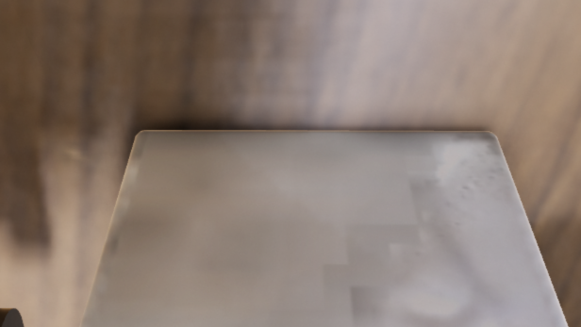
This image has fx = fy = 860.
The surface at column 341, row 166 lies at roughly 0.119 m from the camera.
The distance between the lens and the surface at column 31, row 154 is 0.131 m.
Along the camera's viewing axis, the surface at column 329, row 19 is 0.119 m out.
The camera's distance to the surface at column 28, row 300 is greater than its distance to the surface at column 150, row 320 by 0.054 m.
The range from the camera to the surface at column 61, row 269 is 0.144 m.
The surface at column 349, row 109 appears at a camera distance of 0.127 m.
